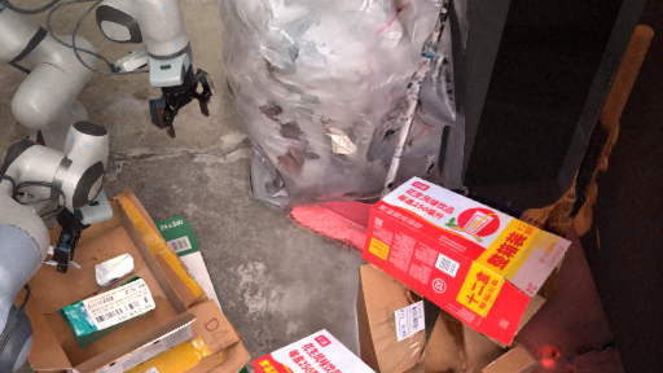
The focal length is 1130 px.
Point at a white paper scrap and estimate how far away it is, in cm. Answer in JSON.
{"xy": [119, 266], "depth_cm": 246.1}
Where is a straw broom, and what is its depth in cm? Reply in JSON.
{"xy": [600, 140], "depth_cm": 223.7}
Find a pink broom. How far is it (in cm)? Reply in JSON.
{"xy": [336, 215], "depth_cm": 273.5}
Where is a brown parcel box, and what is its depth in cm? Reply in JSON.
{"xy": [390, 352], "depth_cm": 234.3}
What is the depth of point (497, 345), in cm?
234.1
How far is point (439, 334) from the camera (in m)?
2.396
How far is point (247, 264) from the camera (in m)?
2.674
